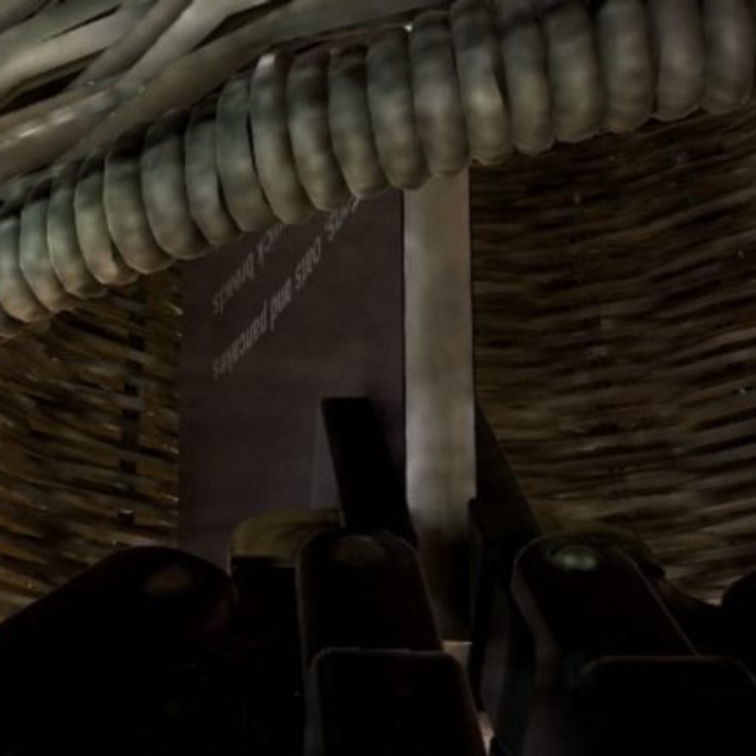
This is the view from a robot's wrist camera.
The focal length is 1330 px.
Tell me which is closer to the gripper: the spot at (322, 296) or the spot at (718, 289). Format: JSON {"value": "spot at (322, 296)"}
